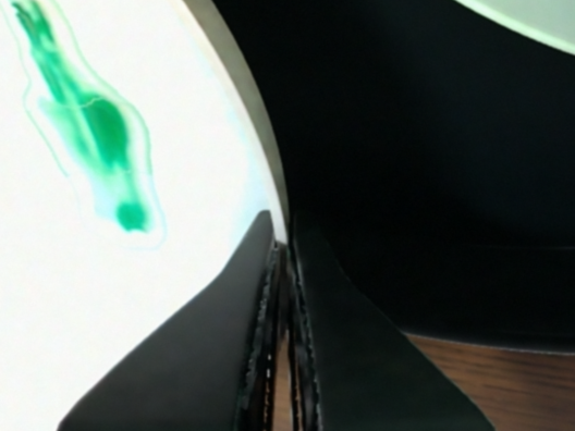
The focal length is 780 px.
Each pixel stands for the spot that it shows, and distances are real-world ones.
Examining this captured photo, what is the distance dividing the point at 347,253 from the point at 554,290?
0.183 feet

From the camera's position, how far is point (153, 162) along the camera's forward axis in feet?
0.556

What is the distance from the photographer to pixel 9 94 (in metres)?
0.173

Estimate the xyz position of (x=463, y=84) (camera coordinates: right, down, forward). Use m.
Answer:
(0.038, -0.028, 0.170)

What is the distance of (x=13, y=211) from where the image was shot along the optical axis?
198 mm

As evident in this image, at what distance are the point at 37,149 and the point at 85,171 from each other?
0.013 metres

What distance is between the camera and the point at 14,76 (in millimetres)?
169

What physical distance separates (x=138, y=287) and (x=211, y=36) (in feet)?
0.295

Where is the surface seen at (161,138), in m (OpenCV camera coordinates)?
(-0.026, -0.016, 0.164)

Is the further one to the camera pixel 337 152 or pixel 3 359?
pixel 3 359

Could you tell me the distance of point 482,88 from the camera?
0.169 m

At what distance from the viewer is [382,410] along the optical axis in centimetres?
9.2

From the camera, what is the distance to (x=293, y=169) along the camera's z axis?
21.4 centimetres

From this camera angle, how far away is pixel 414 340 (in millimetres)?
251

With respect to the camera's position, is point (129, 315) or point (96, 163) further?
point (129, 315)

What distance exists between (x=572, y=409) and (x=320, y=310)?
0.157 m

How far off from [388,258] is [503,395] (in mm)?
74

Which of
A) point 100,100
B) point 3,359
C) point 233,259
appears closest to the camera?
point 233,259

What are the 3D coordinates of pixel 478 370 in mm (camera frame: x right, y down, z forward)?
(60, 49, 248)

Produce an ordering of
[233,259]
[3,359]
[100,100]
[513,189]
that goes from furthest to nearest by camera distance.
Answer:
1. [3,359]
2. [513,189]
3. [100,100]
4. [233,259]

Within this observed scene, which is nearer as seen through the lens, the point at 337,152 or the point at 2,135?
the point at 2,135

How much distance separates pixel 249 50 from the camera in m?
0.190

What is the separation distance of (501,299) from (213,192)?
77 mm
